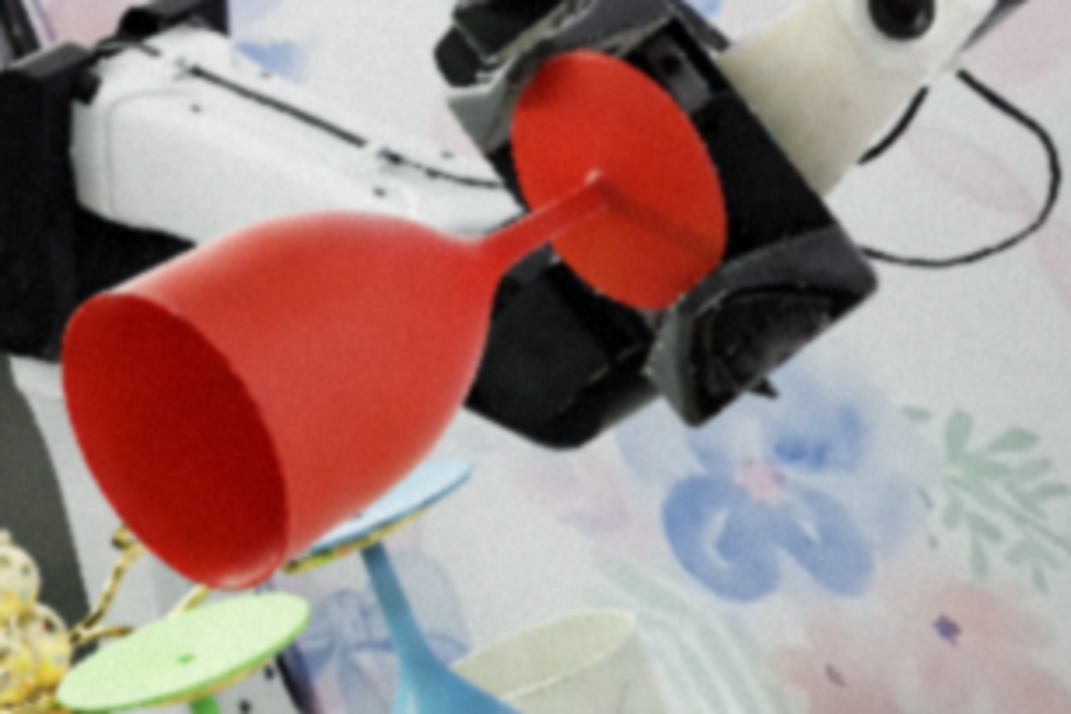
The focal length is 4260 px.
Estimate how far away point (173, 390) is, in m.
1.112
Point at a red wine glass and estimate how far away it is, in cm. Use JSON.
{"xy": [232, 390], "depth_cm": 112.1}
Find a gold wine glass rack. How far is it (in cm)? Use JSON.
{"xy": [5, 586], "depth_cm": 128.0}
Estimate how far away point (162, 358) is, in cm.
110.9
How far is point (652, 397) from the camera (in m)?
1.356
